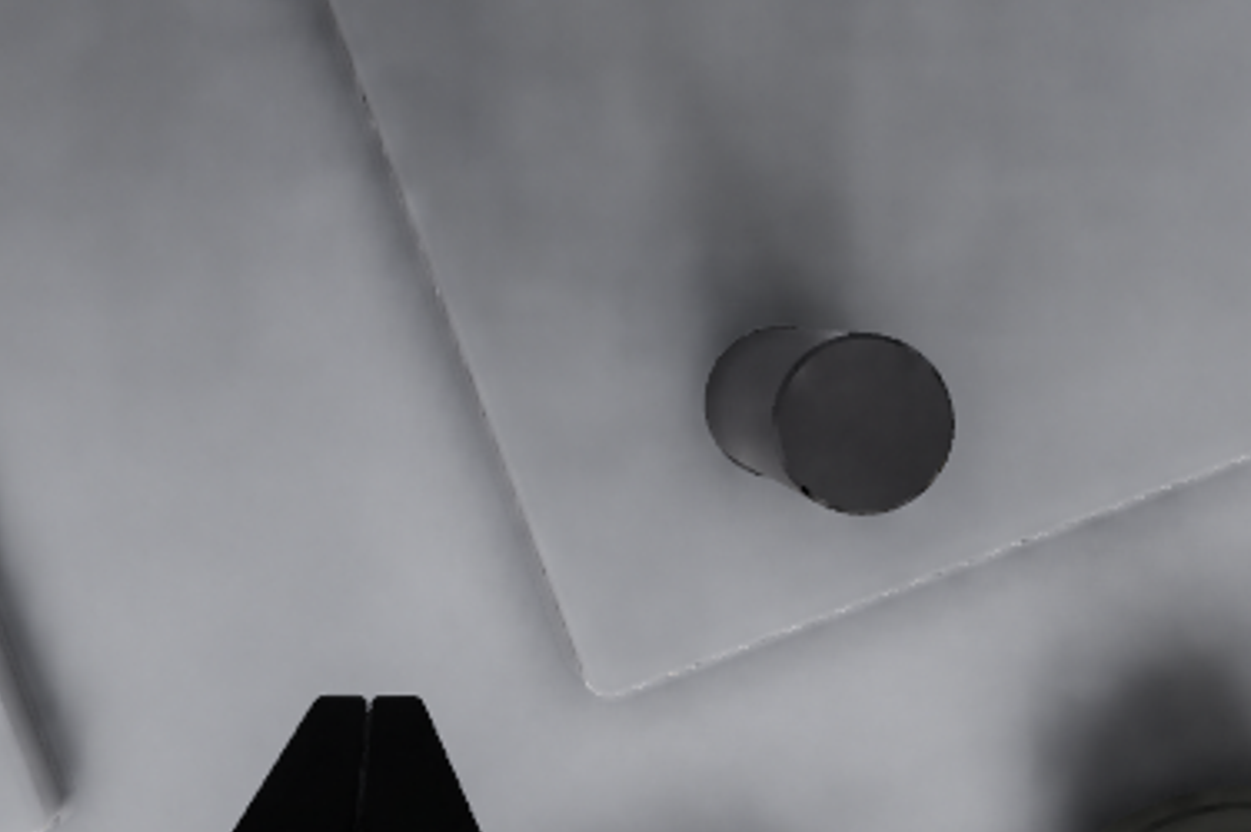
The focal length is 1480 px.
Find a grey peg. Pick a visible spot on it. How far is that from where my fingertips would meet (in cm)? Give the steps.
Where the fingertips would meet: at (368, 739), depth ≈ 12.0 cm
Grey peg: at (816, 394), depth ≈ 13.0 cm
Forward = object depth − fingertip depth = 13.0 − 12.0 = 1.0 cm
Right of the fingertips ≈ 3.9 cm
Down from the fingertips ≈ -2.8 cm
Total distance = √(forward² + right² + down²) = √(1.0² + 3.9² + (-2.8)²) = 4.9 cm
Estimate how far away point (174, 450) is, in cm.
17.9
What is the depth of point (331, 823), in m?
0.10
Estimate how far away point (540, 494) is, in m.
0.17
